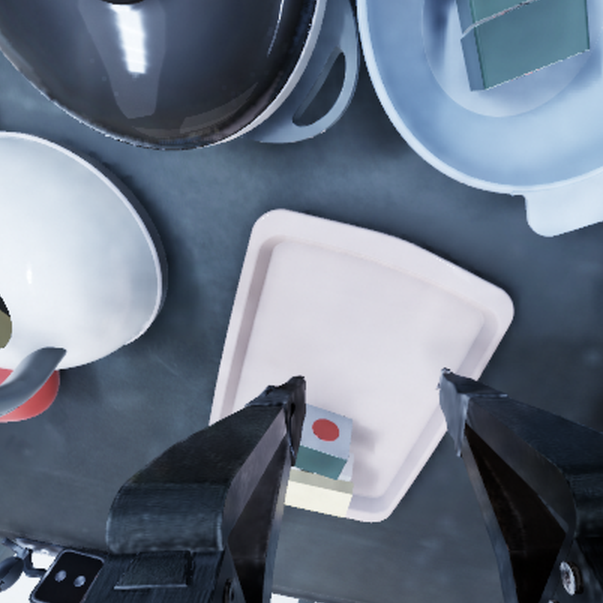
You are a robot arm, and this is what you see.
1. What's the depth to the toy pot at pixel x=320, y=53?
14.2 cm
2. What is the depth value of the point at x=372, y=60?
13.5 cm
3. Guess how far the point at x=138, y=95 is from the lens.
14.2 cm
